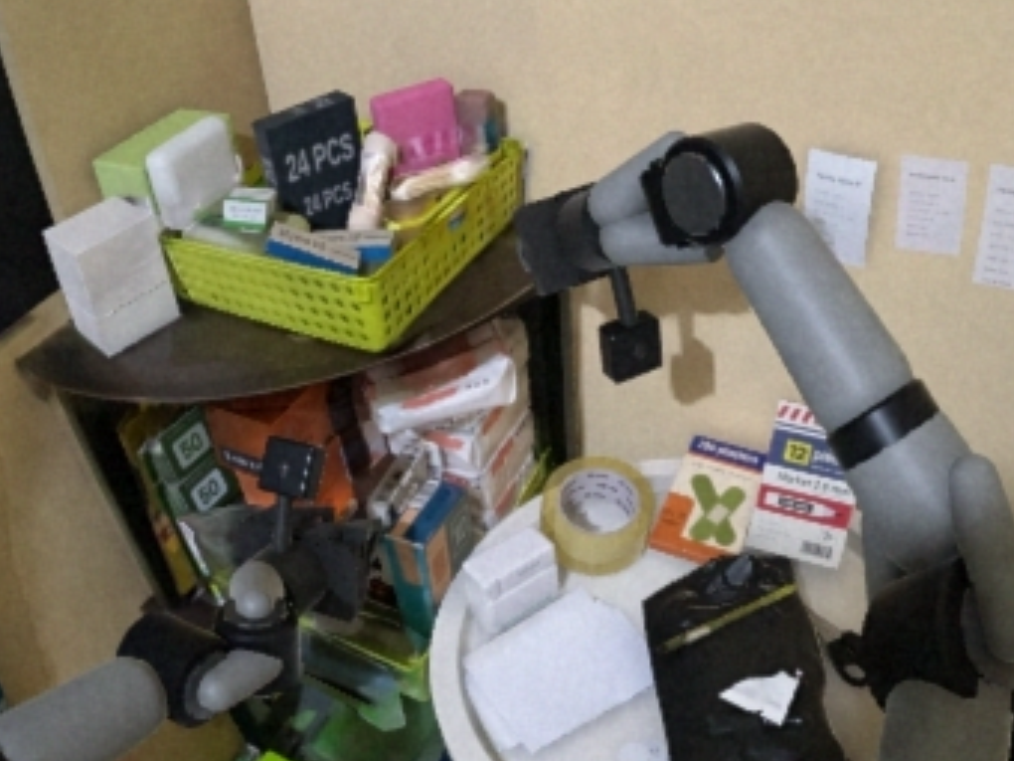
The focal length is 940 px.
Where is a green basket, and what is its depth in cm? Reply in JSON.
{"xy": [365, 308], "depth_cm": 70.8}
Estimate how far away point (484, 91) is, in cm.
82.4
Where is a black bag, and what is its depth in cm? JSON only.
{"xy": [776, 643], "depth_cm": 71.8}
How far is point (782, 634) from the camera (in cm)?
72.7
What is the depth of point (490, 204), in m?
0.834
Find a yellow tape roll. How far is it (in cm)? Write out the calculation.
Position in the image: (618, 478)
Opposite edges: (597, 457), (597, 575)
Apparent size = 575 − 457 = 118 px
Real size ≈ 11.7 cm
Depth = focal length × real size ÷ apparent size = 940 × 11.7 ÷ 118 = 93.2 cm
